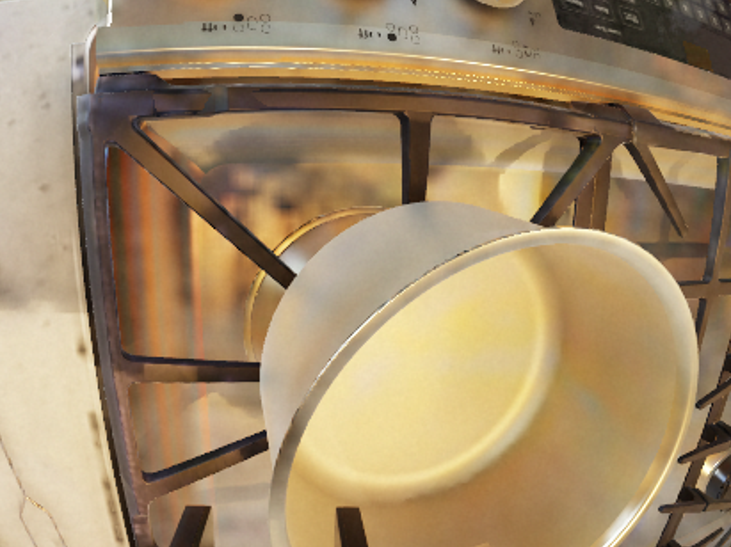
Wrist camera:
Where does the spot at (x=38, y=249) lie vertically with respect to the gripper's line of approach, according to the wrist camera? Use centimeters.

up 8.0 centimeters

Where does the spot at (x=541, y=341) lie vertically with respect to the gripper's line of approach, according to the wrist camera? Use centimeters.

up 3.0 centimeters

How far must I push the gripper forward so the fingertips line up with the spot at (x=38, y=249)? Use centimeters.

11.9 centimeters

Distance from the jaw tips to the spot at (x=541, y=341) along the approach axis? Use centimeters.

13.1 centimeters

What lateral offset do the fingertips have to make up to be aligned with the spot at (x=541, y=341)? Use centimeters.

right 13.6 centimeters

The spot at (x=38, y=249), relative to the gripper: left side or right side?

left

